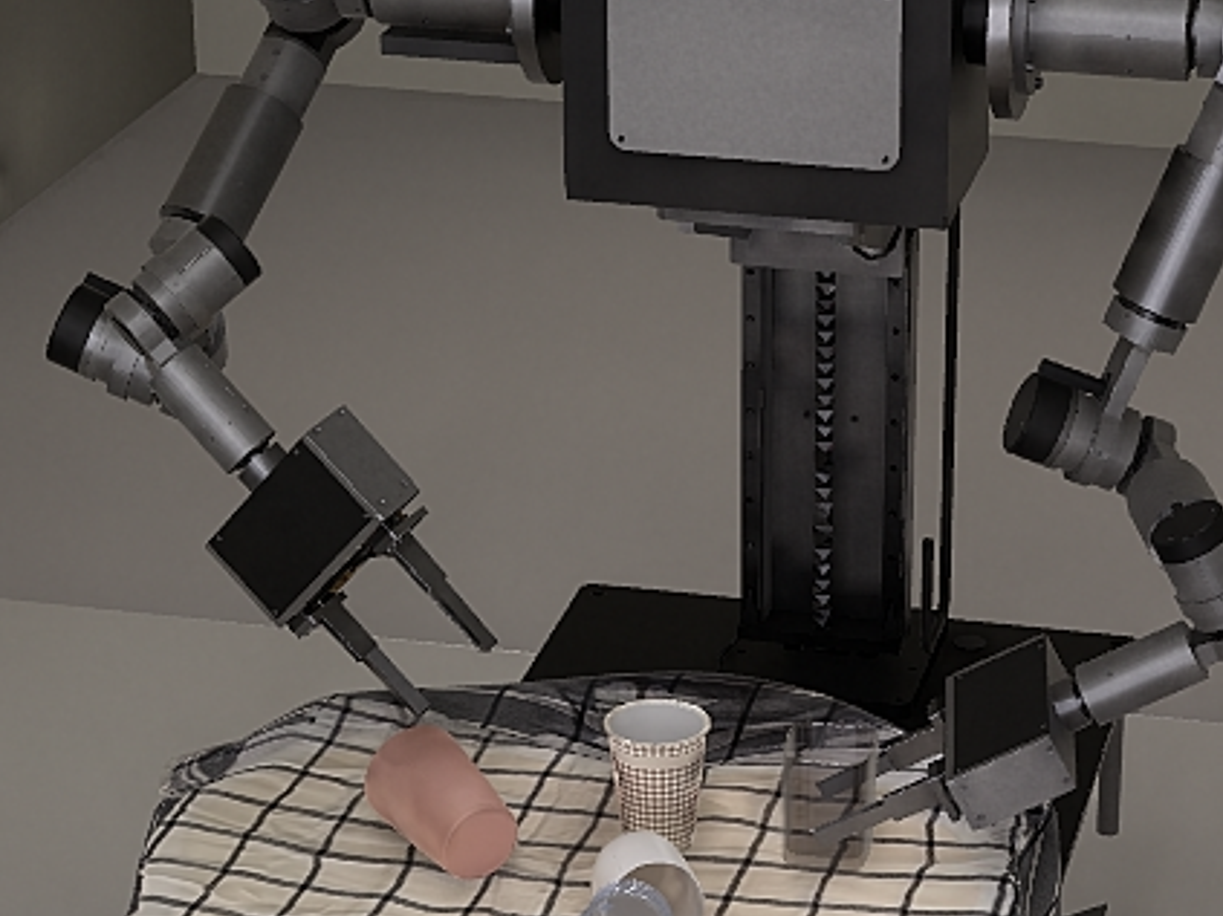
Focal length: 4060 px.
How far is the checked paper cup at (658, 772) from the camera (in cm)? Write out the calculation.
Real size ≈ 6.2 cm
Edge pixels: (613, 766), (702, 779)
Size in the image = √((702 - 613)² + (779 - 766)²) = 90 px
Depth = focal length × real size / size in the image = 4060 × 6.2 / 90 = 279.7 cm
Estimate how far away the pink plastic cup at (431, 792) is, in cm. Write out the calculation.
Real size ≈ 11.9 cm
Edge pixels: (385, 746), (502, 863)
Size in the image = √((502 - 385)² + (863 - 746)²) = 165 px
Depth = focal length × real size / size in the image = 4060 × 11.9 / 165 = 292.8 cm
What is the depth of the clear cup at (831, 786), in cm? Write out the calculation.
Real size ≈ 10.5 cm
Edge pixels: (831, 722), (831, 871)
Size in the image = 871 - 722 = 149 px
Depth = focal length × real size / size in the image = 4060 × 10.5 / 149 = 286.1 cm
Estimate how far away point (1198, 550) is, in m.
2.681
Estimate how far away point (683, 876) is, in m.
2.732
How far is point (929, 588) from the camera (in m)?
3.350
